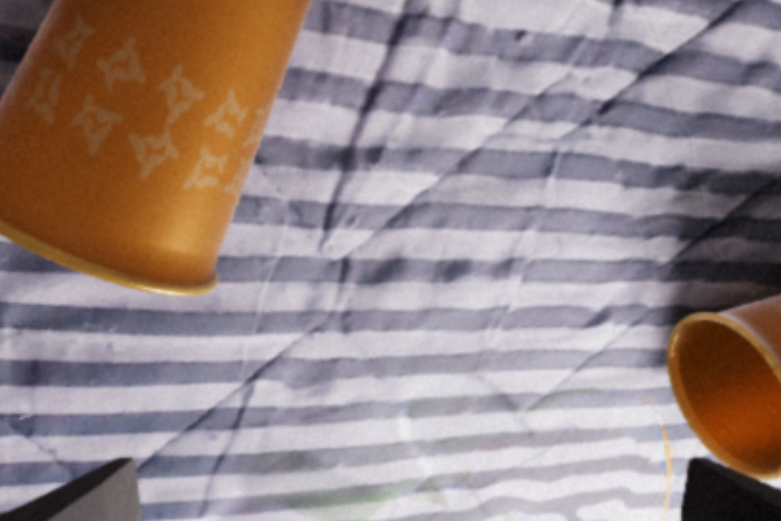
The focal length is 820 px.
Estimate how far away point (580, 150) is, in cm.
29.8
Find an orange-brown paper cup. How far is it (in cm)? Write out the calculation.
Position in the image: (175, 90)
Edges: (31, 42), (256, 154)
Apparent size = sqrt((256 - 31)**2 + (154 - 42)**2) = 251 px
Actual size ~ 5.7 cm
Distance from the camera = focal length * actual size / apparent size = 820 * 5.7 / 251 = 18.6 cm
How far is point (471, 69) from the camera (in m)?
0.269
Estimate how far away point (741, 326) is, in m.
0.316
